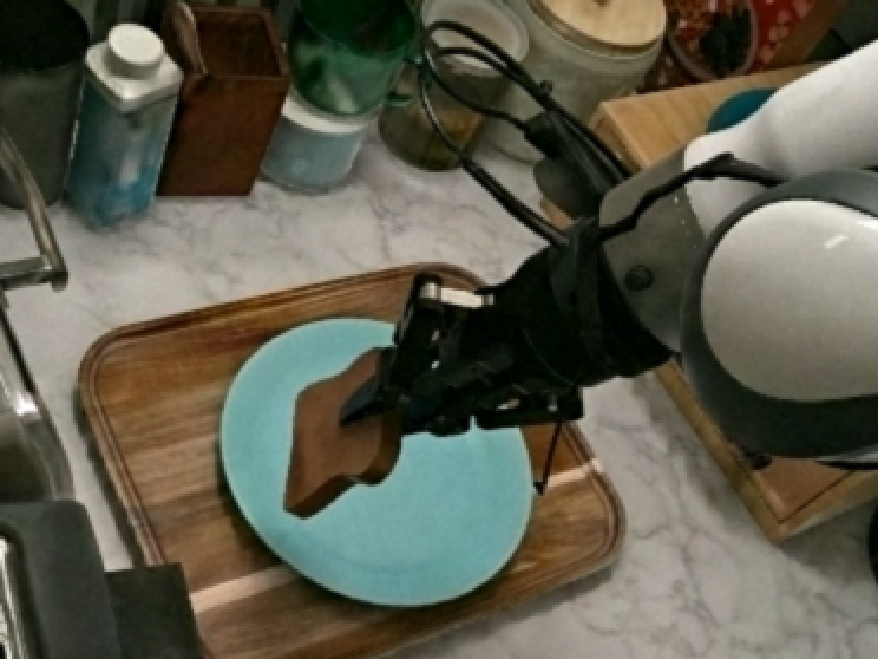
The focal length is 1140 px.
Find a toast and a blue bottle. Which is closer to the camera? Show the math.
Toast: pixel (319, 454), depth ≈ 68.8 cm
Blue bottle: pixel (119, 138), depth ≈ 87.6 cm
Comparison: 68.8 < 87.6
Answer: toast
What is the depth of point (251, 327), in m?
0.933
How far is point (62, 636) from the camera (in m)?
0.584
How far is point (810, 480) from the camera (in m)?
0.928
